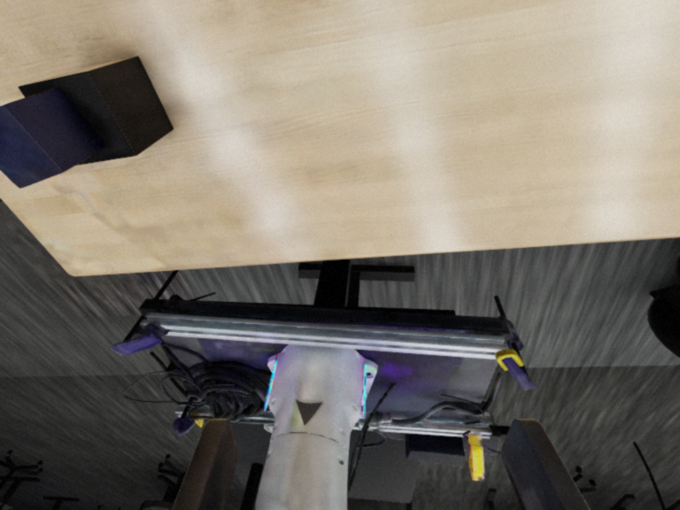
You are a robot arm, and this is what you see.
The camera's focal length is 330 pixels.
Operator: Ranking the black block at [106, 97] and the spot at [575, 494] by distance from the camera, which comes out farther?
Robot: The black block at [106, 97] is more distant.
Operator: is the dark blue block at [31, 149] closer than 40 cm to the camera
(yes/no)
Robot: yes
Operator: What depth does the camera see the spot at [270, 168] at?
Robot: Approximately 35.7 cm.
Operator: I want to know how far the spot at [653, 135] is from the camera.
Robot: About 30.1 cm from the camera.
